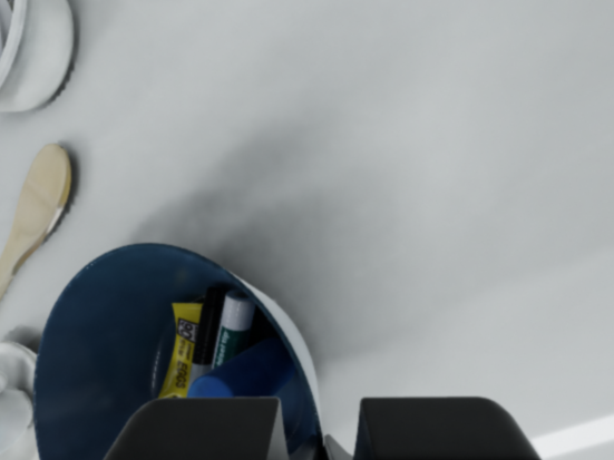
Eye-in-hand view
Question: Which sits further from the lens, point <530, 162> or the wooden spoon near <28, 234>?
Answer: the wooden spoon near <28, 234>

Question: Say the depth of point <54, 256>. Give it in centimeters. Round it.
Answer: about 29 centimeters

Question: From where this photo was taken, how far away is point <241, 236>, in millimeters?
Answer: about 215 millimeters

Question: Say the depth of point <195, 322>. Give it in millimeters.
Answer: about 215 millimeters

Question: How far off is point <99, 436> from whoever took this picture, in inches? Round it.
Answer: about 8 inches

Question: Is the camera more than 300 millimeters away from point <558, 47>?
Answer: no

